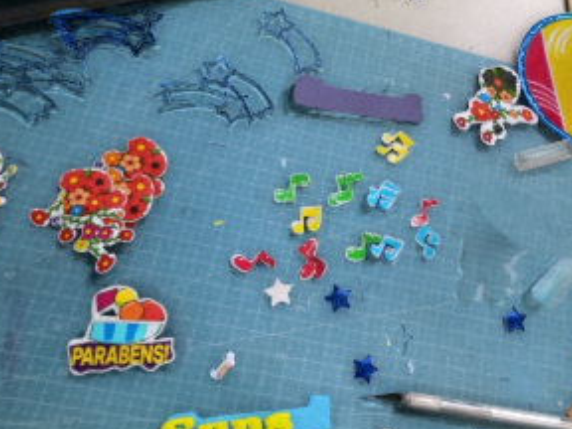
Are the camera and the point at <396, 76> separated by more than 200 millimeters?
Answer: Yes
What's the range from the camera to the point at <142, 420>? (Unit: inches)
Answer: 9.6
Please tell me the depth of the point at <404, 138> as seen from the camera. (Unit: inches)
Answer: 11.0
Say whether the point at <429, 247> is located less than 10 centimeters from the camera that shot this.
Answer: No
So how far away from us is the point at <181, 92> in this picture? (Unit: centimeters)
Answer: 28.6
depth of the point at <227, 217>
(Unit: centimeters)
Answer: 26.8
